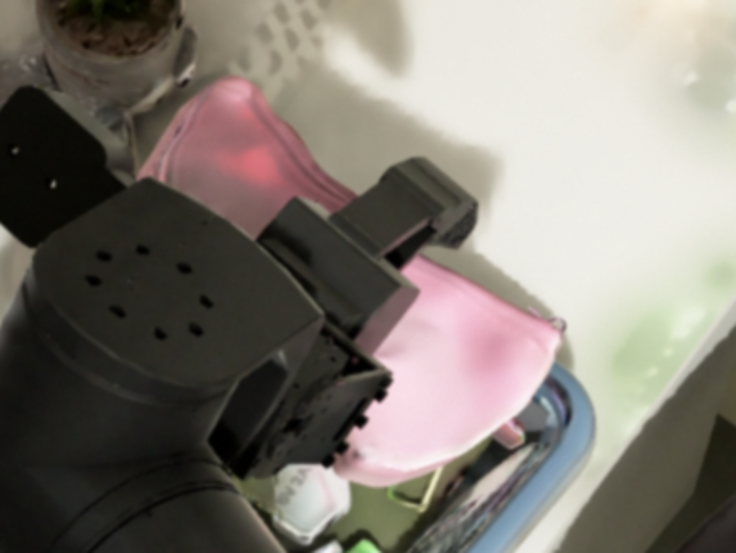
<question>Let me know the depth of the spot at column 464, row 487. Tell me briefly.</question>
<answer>It's about 1.69m away.</answer>
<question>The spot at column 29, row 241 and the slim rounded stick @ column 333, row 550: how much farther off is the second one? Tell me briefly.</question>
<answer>0.24m, approximately.</answer>
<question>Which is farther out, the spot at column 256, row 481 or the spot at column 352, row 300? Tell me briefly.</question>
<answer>The spot at column 256, row 481, I'd say.</answer>
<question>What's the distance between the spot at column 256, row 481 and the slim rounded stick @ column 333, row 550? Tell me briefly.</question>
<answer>Approximately 0.04m.</answer>
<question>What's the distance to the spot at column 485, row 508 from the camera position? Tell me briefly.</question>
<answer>It's roughly 1.62m from the lens.</answer>
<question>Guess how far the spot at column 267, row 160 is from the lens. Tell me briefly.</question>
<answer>Close to 1.55m.</answer>
